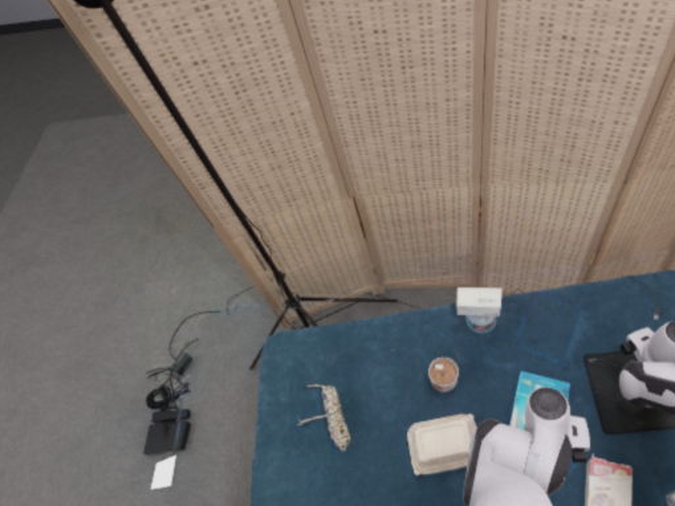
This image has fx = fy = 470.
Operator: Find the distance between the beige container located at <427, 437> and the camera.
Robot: Approximately 1.21 meters.
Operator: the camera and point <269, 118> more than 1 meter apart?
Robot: Yep
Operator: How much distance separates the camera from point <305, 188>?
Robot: Somewhere near 1.74 meters.
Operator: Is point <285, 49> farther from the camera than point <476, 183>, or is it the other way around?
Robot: Point <476, 183>, I'd say.
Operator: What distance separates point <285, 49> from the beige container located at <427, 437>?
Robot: Roughly 1.11 meters.
